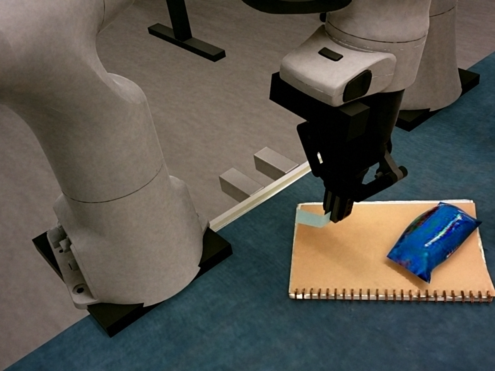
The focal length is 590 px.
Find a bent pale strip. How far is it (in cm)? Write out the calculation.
Position in the image: (305, 218)
Endpoints: (296, 217), (329, 219)
Size in pixels = sqrt((329 - 296)^2 + (219 - 217)^2) = 33 px
True size: about 3.6 cm
Depth = focal length * true size / size in pixels = 590 * 3.6 / 33 = 64.4 cm
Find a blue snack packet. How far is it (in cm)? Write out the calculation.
Position in the image: (451, 232)
Endpoints: (413, 220), (452, 254)
Size in pixels = sqrt((452 - 413)^2 + (254 - 220)^2) = 52 px
True size: about 5.5 cm
Depth = focal length * true size / size in pixels = 590 * 5.5 / 52 = 62.4 cm
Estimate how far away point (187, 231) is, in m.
0.67
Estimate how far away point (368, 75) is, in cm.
47.8
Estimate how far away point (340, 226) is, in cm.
70.4
